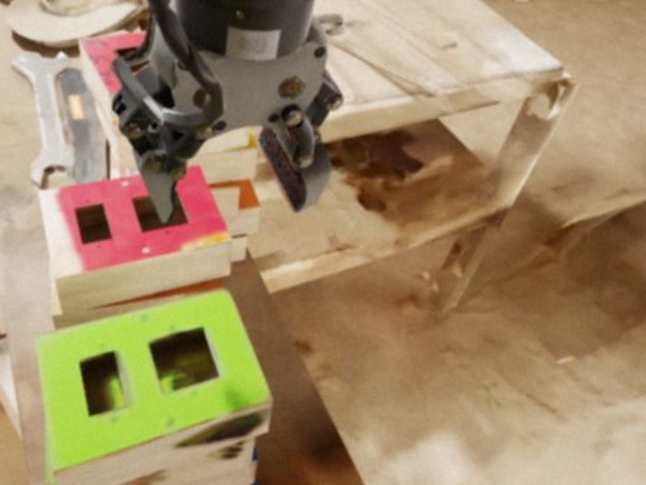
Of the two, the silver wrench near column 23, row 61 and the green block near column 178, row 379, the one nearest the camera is the green block.
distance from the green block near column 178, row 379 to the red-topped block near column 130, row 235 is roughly 10 centimeters
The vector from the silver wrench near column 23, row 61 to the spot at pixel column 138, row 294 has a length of 56 centimeters.
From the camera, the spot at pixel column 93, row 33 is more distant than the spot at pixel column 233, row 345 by 50 centimeters.
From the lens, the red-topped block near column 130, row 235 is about 41 centimeters away.
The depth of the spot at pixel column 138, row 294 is 42 centimeters.
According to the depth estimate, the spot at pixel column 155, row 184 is 30 centimeters from the camera.
